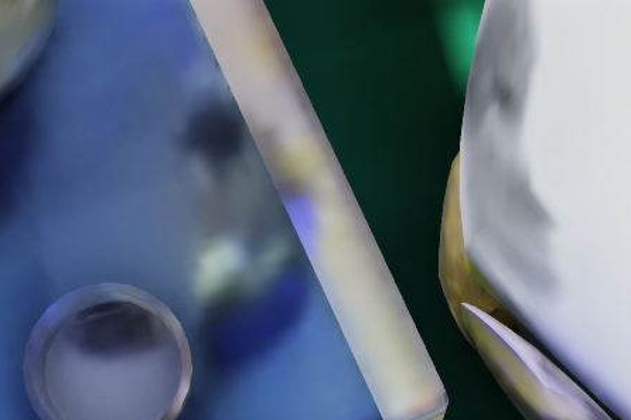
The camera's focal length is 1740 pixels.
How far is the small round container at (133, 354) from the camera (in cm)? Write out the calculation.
Real size ≈ 3.9 cm
Edge pixels: (22, 366), (192, 366)
Apparent size = 192 - 22 = 170 px
Depth = focal length * real size / apparent size = 1740 * 3.9 / 170 = 39.9 cm
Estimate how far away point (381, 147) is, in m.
0.522
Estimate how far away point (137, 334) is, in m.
0.405
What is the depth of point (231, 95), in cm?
41.2
